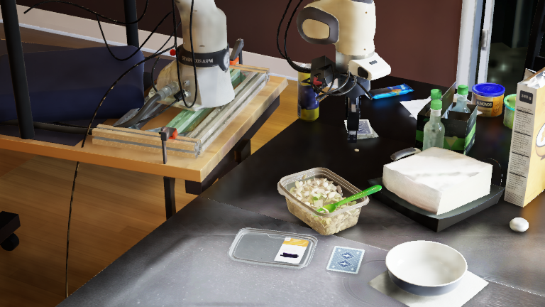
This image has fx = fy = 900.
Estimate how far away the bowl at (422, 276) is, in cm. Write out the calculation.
True span ≈ 15.2 cm
Edge pixels: (387, 268), (466, 268)
Apparent span = 466 - 387 = 79 px
Distance from the camera = focal length · true span / apparent span = 900 · 15.2 / 79 = 173.2 cm
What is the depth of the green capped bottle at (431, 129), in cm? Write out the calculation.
True span ≈ 4.9 cm
Edge pixels: (423, 129), (444, 130)
Apparent span = √((444 - 423)² + (130 - 129)²) = 21 px
Distance from the camera = focal length · true span / apparent span = 900 · 4.9 / 21 = 210.0 cm
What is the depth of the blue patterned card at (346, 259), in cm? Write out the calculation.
True span ≈ 6.2 cm
Edge pixels: (330, 257), (361, 261)
Apparent span = √((361 - 330)² + (261 - 257)²) = 31 px
Distance from the camera = focal length · true span / apparent span = 900 · 6.2 / 31 = 180.0 cm
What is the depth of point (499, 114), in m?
2.43
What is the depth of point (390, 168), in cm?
199.3
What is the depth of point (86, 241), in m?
3.26
